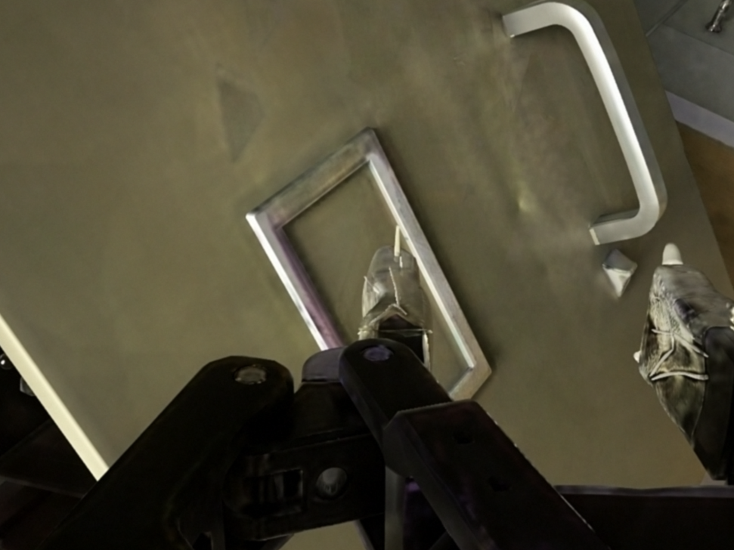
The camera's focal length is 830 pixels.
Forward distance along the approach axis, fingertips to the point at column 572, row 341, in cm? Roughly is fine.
12 cm.

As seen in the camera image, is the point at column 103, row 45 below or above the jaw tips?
Above.

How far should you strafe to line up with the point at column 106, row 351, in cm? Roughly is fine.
9 cm left.

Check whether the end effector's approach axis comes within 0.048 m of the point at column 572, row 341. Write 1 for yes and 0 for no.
0

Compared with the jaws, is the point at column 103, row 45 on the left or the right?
Left.

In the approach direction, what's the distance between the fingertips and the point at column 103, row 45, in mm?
38 mm.

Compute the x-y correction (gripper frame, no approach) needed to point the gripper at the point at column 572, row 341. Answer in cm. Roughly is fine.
4 cm right / 7 cm down.

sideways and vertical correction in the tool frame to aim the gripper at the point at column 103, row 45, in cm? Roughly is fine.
9 cm left / 5 cm up.

